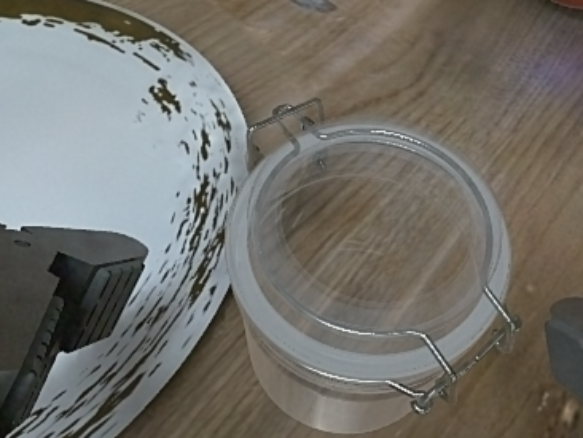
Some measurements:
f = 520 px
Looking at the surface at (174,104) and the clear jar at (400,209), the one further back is the surface at (174,104).
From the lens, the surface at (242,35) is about 306 mm away.
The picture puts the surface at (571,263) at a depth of 226 mm.
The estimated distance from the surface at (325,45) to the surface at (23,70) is 154 mm.
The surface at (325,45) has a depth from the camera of 303 mm.
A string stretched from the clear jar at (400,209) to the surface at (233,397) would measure 106 mm.
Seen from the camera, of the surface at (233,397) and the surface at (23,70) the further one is the surface at (23,70).
